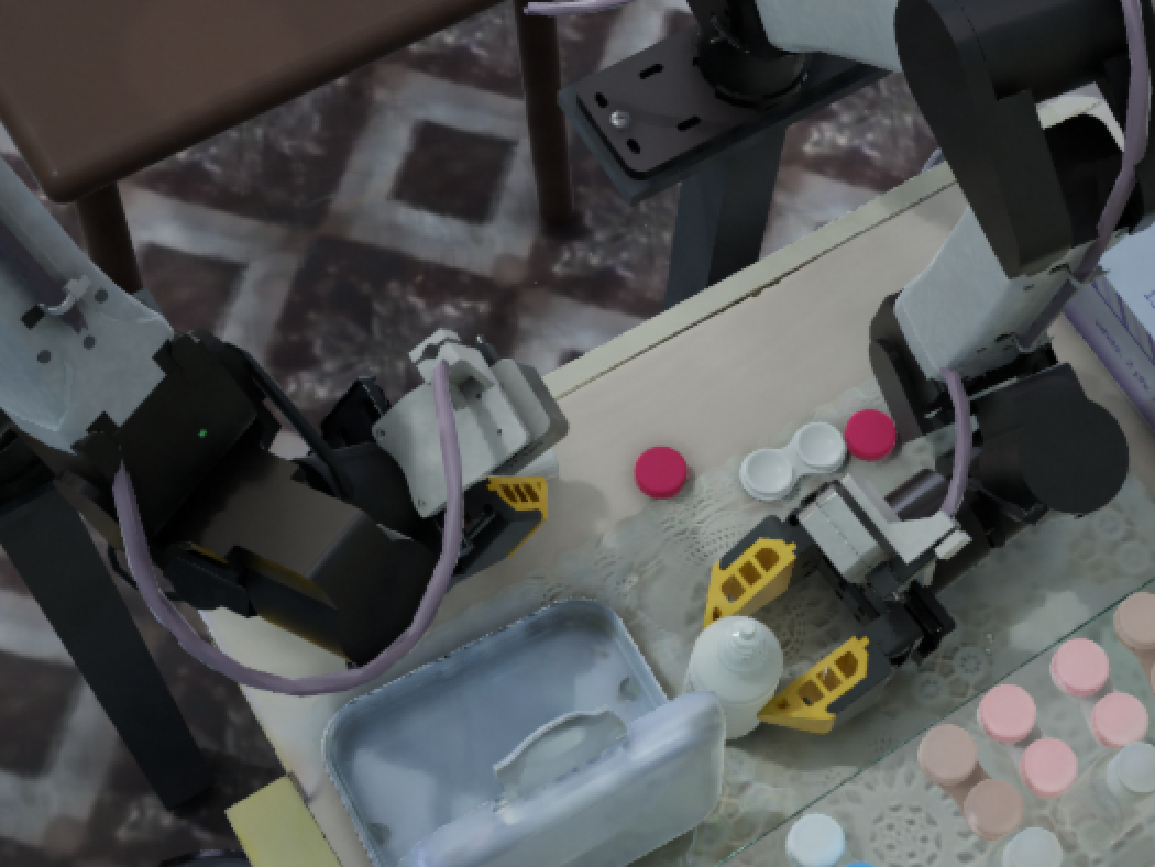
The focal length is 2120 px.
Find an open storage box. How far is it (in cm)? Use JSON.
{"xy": [573, 784], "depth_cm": 90.9}
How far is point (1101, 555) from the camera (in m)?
1.146
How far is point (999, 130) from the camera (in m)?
0.859
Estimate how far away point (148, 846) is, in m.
1.664
